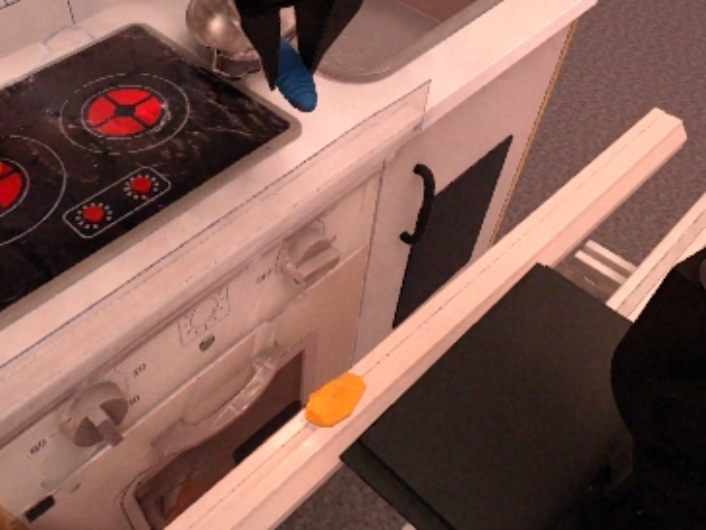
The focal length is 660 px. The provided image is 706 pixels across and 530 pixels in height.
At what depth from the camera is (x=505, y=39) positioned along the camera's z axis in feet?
1.82

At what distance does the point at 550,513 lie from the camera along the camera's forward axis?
11.57 inches

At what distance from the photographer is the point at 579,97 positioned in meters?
1.60

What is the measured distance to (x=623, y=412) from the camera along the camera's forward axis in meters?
0.22

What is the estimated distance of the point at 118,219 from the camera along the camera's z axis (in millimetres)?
392

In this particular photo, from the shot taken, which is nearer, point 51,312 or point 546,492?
point 546,492

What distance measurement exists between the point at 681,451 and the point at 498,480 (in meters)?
0.12

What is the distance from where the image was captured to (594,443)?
1.039 ft

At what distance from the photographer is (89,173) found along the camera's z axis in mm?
416

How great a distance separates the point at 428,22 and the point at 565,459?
0.50m

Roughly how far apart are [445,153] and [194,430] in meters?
0.31

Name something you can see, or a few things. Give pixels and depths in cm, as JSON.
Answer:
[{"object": "oven knob", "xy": [95, 418], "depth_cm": 35.8}]

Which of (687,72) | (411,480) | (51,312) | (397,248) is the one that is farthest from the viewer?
(687,72)

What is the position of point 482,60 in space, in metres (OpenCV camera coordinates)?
(0.098, -0.158, 0.533)

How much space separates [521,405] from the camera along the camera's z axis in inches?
12.83

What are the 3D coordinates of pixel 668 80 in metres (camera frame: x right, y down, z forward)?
(0.733, -0.432, 1.666)

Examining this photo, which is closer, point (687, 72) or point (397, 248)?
point (397, 248)

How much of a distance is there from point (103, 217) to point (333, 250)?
0.540 feet
